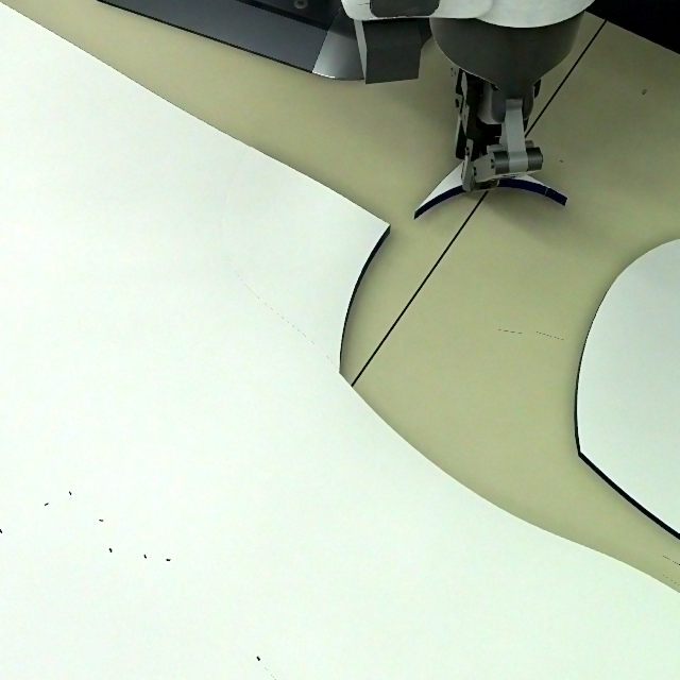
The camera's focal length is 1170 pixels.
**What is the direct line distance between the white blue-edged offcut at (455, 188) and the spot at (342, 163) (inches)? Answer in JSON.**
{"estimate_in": 2.9}

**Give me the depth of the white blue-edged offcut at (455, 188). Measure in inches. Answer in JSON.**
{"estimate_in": 27.3}

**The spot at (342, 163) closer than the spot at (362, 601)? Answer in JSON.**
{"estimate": false}

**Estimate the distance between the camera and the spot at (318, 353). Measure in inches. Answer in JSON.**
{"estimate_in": 25.7}

